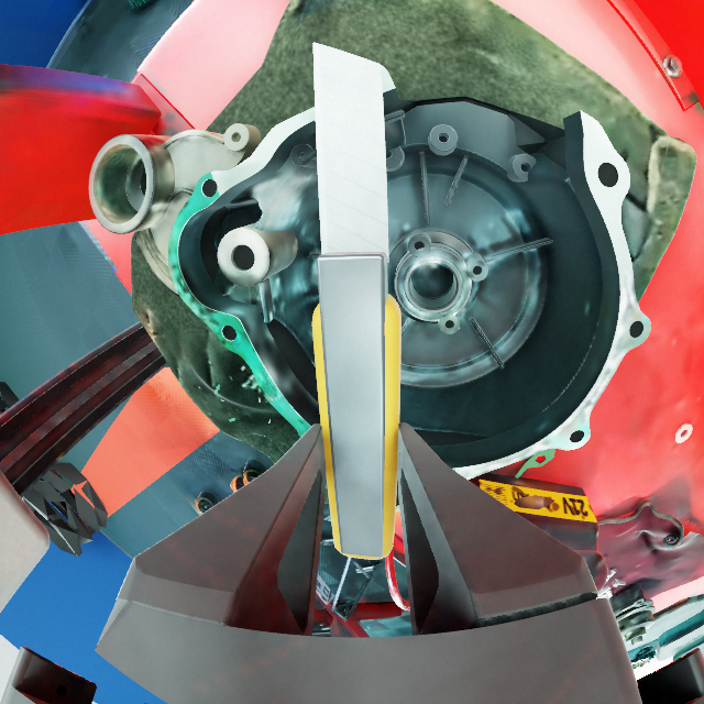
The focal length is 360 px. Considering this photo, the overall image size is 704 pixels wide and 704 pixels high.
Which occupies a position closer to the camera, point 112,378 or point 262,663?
point 262,663

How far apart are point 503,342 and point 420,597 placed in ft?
0.460

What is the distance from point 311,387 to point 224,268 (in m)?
0.068

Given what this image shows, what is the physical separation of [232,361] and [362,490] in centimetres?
14.9

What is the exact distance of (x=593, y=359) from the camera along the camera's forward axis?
0.118 m

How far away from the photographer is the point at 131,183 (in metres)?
0.146

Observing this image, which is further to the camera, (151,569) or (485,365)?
(485,365)

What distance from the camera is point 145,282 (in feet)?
0.718

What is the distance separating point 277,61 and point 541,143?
0.451 feet

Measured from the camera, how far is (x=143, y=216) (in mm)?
129

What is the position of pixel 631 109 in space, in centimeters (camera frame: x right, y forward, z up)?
(14.5, 11.2, 12.6)

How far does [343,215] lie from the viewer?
3.48 inches

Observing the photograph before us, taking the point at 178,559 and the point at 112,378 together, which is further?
the point at 112,378

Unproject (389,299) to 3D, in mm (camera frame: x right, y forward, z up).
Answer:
(10, 94, 14)

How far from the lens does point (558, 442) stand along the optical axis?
0.127 m

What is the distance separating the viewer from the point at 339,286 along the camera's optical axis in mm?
88

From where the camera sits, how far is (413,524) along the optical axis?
0.091 meters
